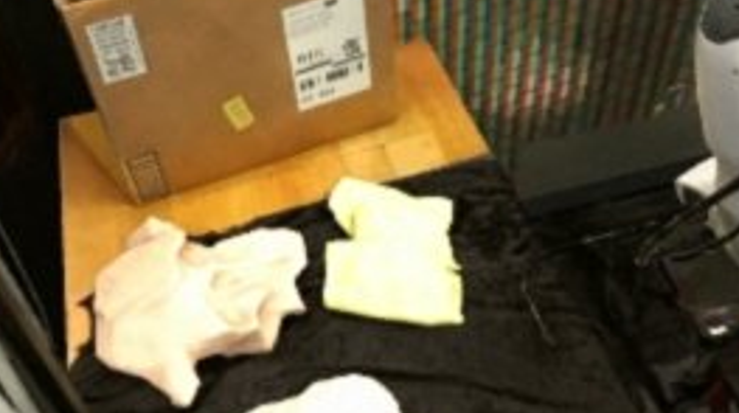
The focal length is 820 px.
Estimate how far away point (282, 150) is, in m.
1.12
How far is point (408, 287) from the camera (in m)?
0.93
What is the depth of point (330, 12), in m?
0.99
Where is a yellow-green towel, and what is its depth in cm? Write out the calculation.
Pixel: (406, 248)
Endpoints: (326, 247), (451, 255)
Span in the image = sqrt((451 - 326)^2 + (255 - 247)^2) = 125 px
True span: about 15.0 cm
Distance from the camera = focal length * true span / span in the image = 820 * 15.0 / 125 = 98.4 cm
